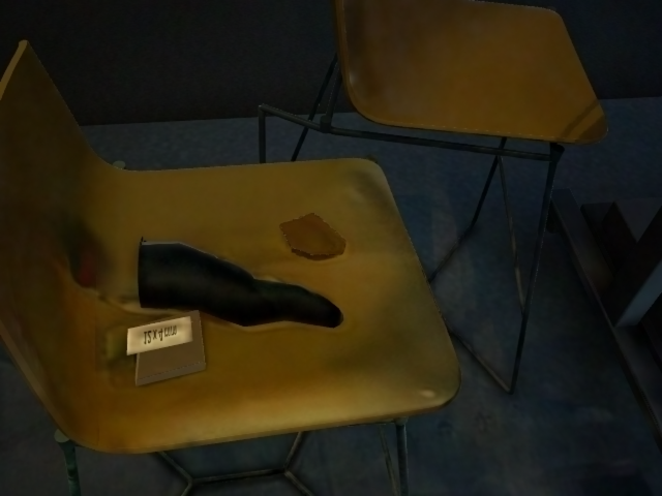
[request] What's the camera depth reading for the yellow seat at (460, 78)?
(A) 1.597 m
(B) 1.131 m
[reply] (B)
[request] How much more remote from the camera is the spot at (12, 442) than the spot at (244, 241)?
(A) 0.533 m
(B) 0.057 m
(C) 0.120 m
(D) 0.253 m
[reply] (A)
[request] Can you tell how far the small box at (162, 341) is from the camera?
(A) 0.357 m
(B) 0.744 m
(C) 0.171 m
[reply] (B)
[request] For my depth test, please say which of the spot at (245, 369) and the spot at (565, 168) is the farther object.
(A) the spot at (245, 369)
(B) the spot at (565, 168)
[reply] (B)
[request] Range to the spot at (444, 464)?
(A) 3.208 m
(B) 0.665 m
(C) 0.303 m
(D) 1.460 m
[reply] (D)
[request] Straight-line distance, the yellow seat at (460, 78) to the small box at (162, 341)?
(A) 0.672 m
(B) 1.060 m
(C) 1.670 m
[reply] (A)
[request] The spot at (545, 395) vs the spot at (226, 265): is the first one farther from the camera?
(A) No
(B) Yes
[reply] (B)
